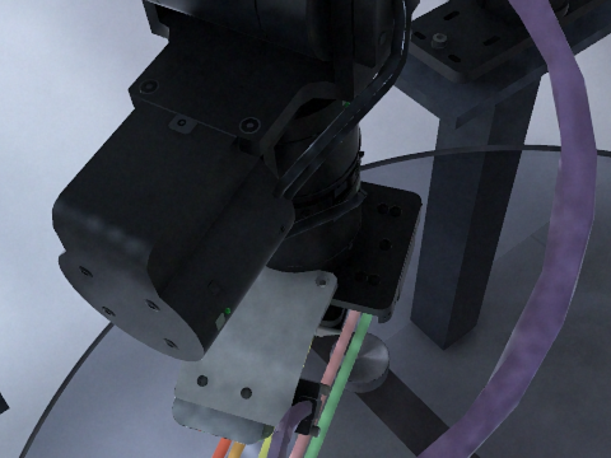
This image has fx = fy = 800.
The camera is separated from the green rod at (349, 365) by 44.6 cm.
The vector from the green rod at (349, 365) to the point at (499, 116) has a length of 31.2 cm.
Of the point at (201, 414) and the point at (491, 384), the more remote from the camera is the point at (201, 414).
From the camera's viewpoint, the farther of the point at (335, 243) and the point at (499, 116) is the point at (499, 116).
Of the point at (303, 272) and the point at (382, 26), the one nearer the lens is the point at (382, 26).
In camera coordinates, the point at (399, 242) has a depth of 36.2 cm.
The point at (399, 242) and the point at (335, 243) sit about 3.6 cm from each other.
